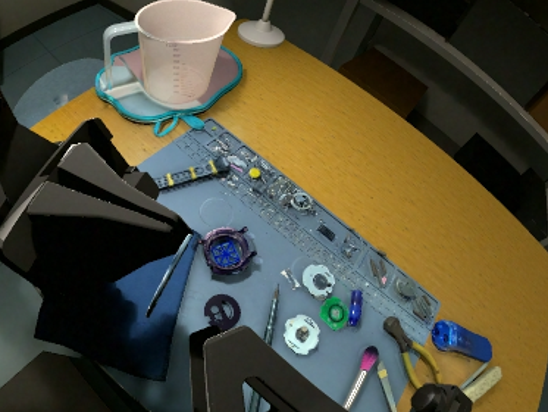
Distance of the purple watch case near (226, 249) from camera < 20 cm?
No
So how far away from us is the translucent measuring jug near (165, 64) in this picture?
35.0 cm
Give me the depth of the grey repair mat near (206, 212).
36.1 cm
